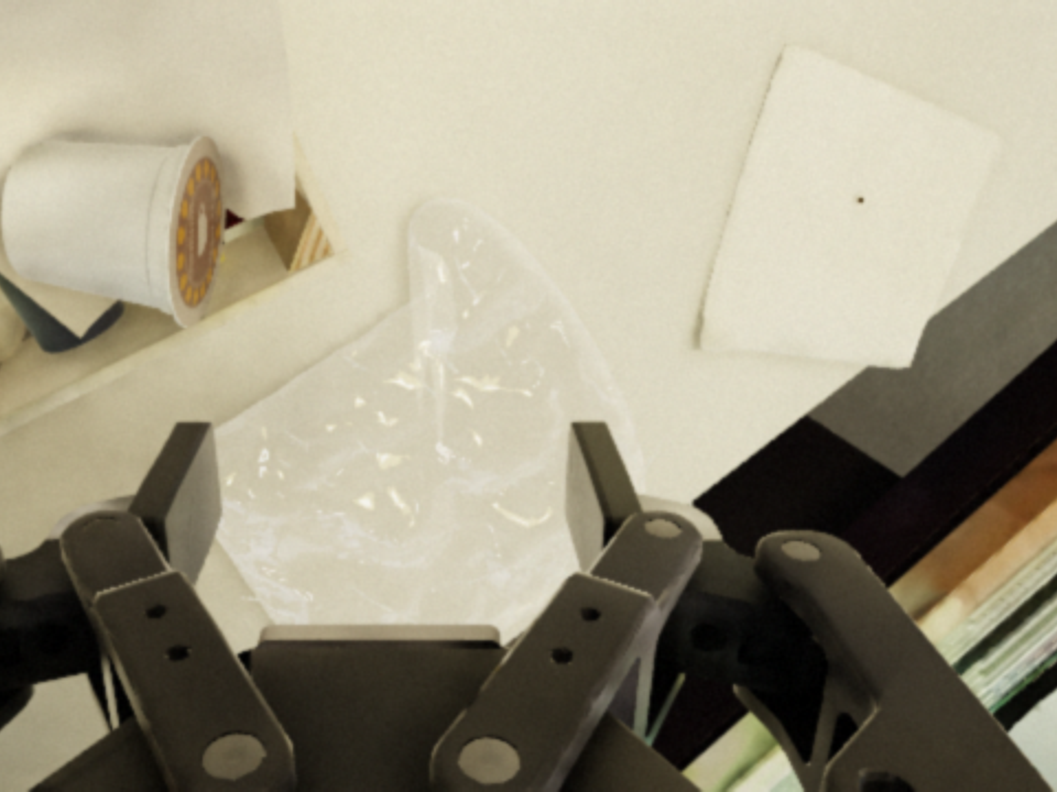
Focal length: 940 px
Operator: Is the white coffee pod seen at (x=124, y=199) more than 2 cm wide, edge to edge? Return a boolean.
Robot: true
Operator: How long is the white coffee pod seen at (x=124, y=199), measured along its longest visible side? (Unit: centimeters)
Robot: 5.8 cm
